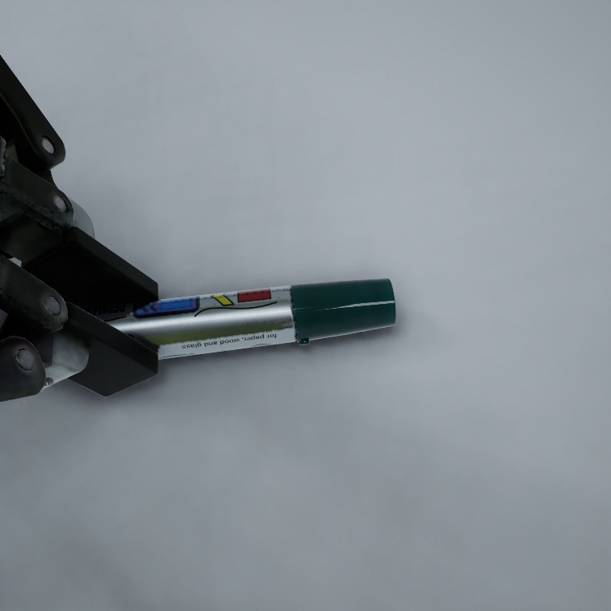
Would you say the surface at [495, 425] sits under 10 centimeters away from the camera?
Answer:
nope
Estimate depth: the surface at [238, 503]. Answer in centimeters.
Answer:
21.2 centimeters
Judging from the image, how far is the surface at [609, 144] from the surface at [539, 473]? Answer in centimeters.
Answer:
13.5 centimeters
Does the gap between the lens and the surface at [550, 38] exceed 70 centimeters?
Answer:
nope
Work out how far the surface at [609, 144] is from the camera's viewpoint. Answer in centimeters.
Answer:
28.3 centimeters
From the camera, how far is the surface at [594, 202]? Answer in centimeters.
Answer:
26.8 centimeters
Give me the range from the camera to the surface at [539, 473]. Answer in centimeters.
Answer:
21.4 centimeters
